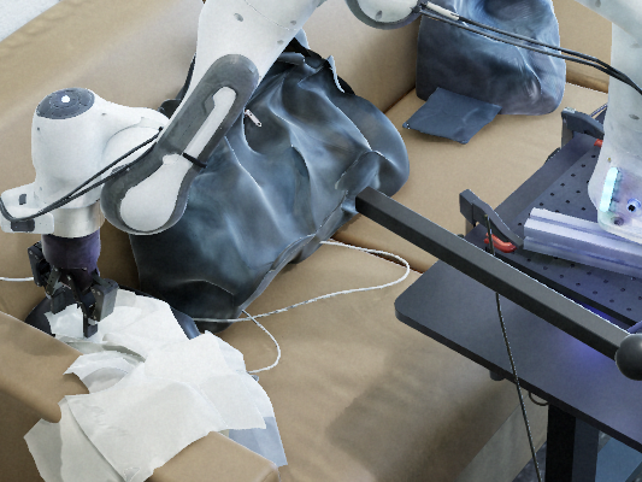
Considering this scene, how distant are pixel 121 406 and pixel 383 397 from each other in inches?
18.87

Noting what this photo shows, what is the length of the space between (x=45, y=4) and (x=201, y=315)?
1.731ft

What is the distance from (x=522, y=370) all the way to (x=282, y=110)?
2.480ft

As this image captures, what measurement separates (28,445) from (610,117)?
0.845 meters

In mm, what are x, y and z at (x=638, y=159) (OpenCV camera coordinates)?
(394, -101, 1896)

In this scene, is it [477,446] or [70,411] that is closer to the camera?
[70,411]

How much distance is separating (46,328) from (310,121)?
1.881 ft

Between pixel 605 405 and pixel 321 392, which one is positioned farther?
pixel 321 392

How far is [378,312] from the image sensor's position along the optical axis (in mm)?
2384

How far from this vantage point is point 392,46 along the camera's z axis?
2.739 meters

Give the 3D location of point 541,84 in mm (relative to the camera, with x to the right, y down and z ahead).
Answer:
(387, -274, 2692)

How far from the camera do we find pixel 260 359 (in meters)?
2.330

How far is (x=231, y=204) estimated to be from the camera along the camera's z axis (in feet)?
7.395

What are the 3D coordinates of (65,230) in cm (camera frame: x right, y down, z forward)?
(-31.8, -1.3, 191.2)

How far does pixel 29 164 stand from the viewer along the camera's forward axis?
2175mm

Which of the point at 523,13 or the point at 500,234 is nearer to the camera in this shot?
the point at 500,234

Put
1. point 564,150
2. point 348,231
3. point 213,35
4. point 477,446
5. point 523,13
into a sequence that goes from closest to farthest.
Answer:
point 213,35
point 564,150
point 477,446
point 348,231
point 523,13

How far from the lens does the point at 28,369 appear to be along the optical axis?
1986 millimetres

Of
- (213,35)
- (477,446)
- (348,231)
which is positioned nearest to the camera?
(213,35)

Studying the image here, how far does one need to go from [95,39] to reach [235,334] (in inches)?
19.62

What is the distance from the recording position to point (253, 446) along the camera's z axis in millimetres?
2092

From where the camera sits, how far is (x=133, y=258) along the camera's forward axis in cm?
234.3

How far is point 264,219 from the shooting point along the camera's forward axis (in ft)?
7.642
